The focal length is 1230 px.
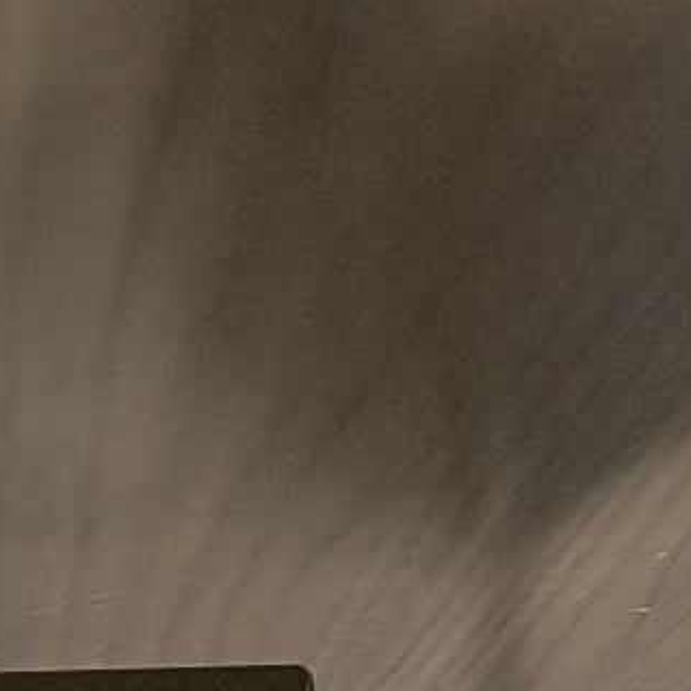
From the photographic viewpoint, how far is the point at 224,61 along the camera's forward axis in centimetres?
10.6

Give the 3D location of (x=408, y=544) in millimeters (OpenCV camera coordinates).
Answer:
(10, 30, 188)

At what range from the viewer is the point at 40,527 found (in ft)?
0.549

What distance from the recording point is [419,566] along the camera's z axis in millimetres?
195

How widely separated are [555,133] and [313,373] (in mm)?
45

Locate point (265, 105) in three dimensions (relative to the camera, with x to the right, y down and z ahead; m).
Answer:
(-0.007, -0.022, 0.111)

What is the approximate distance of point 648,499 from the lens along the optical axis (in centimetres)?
18.9

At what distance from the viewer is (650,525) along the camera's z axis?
0.197 meters

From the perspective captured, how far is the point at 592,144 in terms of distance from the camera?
12.1cm

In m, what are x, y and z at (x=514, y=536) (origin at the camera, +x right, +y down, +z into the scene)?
(0.026, 0.029, 0.192)

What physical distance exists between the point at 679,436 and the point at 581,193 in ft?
0.196

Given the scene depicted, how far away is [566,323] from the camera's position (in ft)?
0.481

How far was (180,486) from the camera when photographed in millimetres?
164

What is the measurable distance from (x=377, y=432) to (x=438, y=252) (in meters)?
0.036

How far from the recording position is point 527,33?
0.108m

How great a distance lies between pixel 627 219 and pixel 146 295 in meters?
0.052
